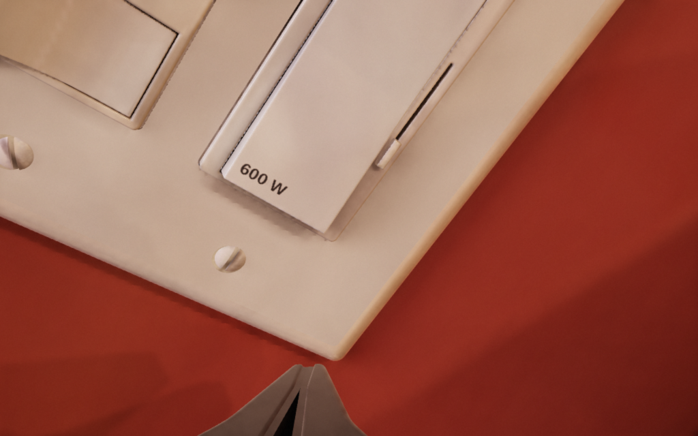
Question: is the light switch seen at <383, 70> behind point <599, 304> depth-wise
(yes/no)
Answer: no

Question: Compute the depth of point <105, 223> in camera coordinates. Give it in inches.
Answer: Point <105, 223> appears at a camera distance of 4.6 in.

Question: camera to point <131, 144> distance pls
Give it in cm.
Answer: Measured from the camera, point <131, 144> is 11.1 cm away.

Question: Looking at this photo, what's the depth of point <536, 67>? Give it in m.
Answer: From the lens, point <536, 67> is about 0.120 m away.

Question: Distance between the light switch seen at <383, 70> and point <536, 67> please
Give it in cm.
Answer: The estimated distance from point <536, 67> to the light switch seen at <383, 70> is 3.4 cm.

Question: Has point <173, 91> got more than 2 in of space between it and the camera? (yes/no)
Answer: yes

